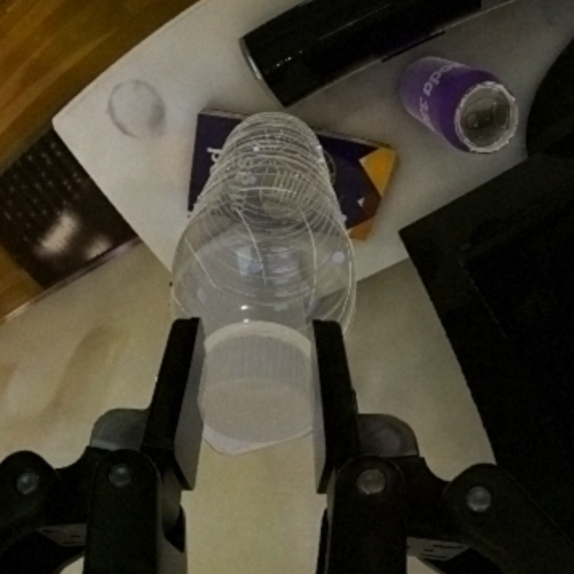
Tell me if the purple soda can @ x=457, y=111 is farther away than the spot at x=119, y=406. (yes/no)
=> No.
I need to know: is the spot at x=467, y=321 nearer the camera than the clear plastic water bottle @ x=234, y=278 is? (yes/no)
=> No.
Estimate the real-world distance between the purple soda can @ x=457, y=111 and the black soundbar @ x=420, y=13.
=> 80 mm.
